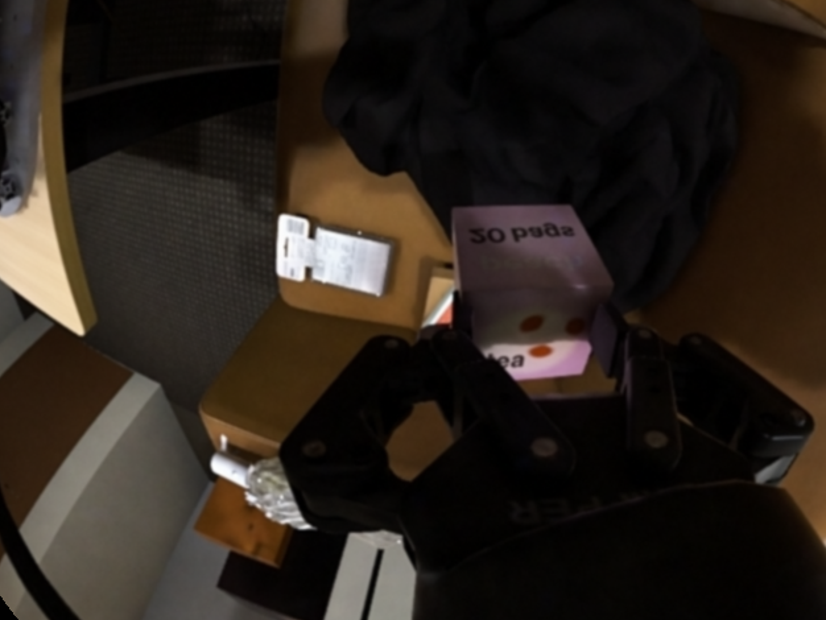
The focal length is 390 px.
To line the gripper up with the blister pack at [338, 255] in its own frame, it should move 20 cm left and 9 cm down.
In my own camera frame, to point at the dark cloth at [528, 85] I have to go up.
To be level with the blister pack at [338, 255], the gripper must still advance 34 cm.
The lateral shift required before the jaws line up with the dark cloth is 2 cm right.
